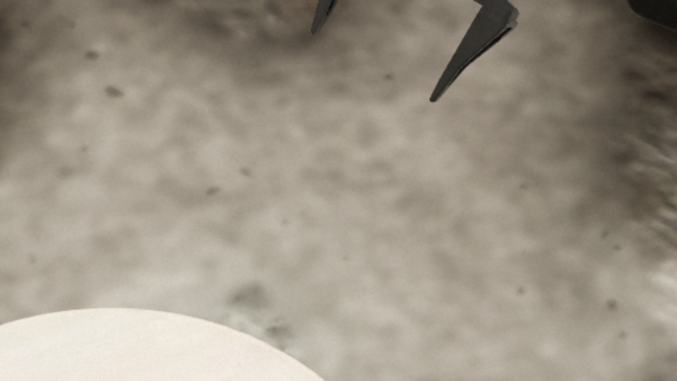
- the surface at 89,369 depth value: 135 cm
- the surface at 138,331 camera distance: 136 cm
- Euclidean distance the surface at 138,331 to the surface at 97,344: 2 cm
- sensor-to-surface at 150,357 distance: 135 cm
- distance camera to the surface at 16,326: 136 cm
